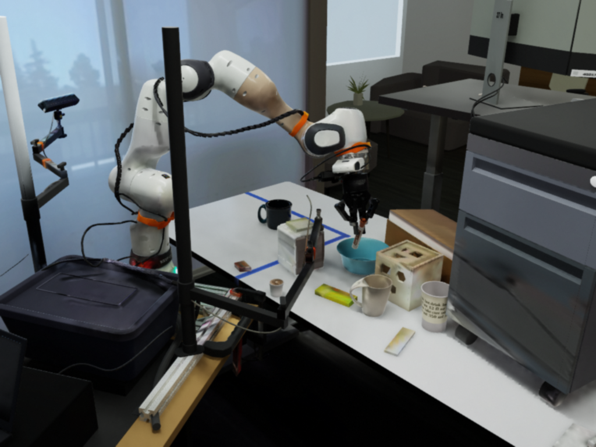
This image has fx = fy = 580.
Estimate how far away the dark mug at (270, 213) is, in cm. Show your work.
Real size ~ 13.3 cm
Edge pixels: (257, 213), (290, 215)
Apparent size = sqrt((290 - 257)**2 + (215 - 213)**2) = 33 px
Distance = focal length * real size / apparent size = 580 * 13.3 / 33 = 233.8 cm
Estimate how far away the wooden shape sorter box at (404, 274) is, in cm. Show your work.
Real size ~ 20.0 cm
Edge pixels: (393, 303), (417, 244)
Apparent size = sqrt((417 - 393)**2 + (303 - 244)**2) = 64 px
Distance = focal length * real size / apparent size = 580 * 20.0 / 64 = 181.2 cm
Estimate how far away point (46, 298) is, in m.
1.434
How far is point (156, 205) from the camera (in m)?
1.572
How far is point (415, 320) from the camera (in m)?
1.655
